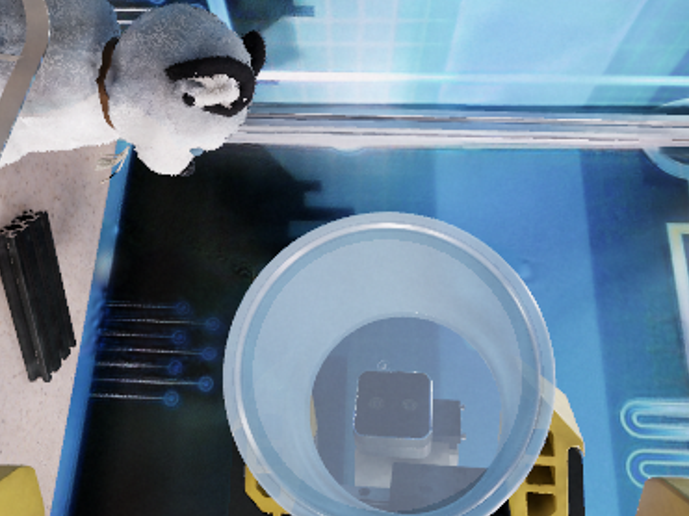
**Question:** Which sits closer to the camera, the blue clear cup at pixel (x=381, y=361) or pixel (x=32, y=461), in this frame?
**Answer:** The blue clear cup at pixel (x=381, y=361)

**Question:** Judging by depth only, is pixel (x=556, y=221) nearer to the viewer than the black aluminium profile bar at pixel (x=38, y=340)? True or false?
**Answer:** False

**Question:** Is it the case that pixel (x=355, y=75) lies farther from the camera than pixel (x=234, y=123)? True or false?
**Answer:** True

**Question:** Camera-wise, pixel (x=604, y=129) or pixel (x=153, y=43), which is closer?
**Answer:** Pixel (x=153, y=43)

